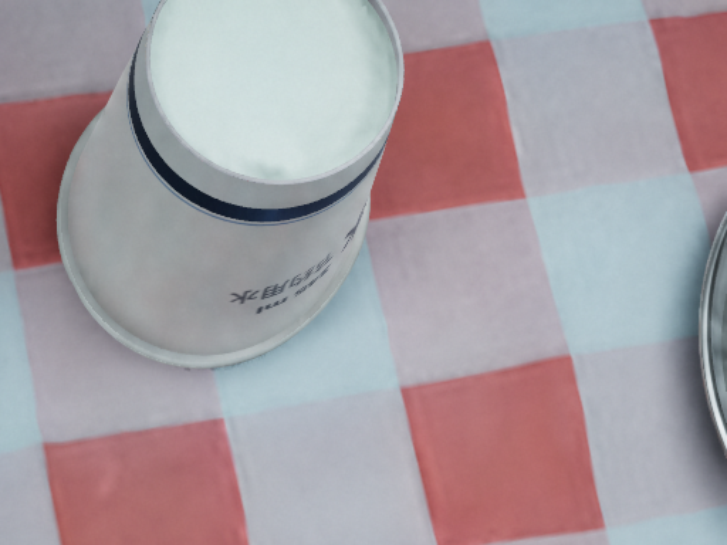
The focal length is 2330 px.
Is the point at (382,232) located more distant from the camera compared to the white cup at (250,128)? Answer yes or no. yes
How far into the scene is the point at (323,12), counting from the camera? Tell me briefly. The depth of the point at (323,12) is 18.2 in.
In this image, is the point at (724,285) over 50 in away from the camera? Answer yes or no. no
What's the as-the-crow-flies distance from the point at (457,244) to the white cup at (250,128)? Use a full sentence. The real-world distance between the point at (457,244) and the white cup at (250,128) is approximately 4.0 in.
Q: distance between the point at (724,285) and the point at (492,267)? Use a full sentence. In the real scene, the point at (724,285) and the point at (492,267) are separated by 2.2 in, point to point.
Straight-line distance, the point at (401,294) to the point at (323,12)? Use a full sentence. The 3D distance between the point at (401,294) and the point at (323,12) comes to 3.7 in.
